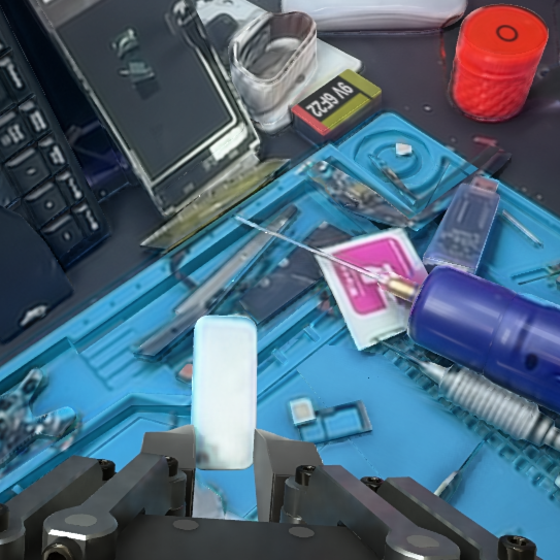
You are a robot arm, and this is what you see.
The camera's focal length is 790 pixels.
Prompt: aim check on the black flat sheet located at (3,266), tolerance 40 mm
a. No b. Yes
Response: a. No

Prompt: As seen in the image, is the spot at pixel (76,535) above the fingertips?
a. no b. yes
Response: a. no

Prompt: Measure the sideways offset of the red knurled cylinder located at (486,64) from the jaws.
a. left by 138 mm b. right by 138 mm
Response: b. right by 138 mm

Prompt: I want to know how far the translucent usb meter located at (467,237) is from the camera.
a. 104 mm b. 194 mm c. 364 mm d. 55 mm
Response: c. 364 mm

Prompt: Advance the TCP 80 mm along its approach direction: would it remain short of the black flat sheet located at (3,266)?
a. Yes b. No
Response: a. Yes

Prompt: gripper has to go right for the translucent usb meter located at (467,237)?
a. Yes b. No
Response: a. Yes

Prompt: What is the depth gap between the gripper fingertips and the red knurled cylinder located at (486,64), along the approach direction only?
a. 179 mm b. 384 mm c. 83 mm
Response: a. 179 mm

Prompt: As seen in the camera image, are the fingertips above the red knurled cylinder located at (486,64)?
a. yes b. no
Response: b. no

